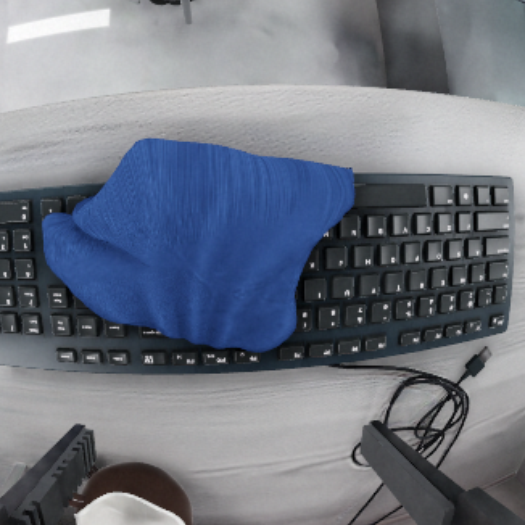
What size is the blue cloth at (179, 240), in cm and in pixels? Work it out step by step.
Real span ≈ 15.8 cm
Edges: (45, 217), (305, 262)
Span in the image = √((305 - 45)² + (262 - 217)²) = 264 px
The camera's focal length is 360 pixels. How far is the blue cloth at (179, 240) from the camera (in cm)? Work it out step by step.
Distance from the camera = focal length × real span / span in the image = 360 × 15.8 / 264 = 21.5 cm
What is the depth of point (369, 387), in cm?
26.6
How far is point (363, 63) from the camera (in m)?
0.90
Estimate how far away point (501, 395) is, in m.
0.27
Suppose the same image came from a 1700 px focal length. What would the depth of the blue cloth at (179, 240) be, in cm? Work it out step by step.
Distance from the camera = focal length × real span / span in the image = 1700 × 15.8 / 264 = 101.7 cm
